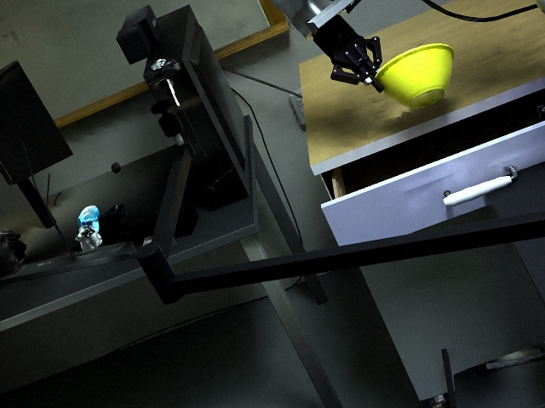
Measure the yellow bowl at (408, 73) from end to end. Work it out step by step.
Physical size: about 14.5 cm
Opposite edges: (386, 94), (452, 61)
Size in the image = sqrt((452 - 386)^2 + (94 - 61)^2) = 74 px
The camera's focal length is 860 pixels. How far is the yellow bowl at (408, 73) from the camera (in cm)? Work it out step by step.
Distance = focal length * physical size / size in the image = 860 * 14.5 / 74 = 168.5 cm
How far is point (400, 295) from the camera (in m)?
2.06
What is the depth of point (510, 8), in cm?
214.3
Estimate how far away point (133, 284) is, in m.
3.16
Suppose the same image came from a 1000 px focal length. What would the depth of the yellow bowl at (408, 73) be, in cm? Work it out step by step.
Distance = focal length * physical size / size in the image = 1000 * 14.5 / 74 = 195.9 cm
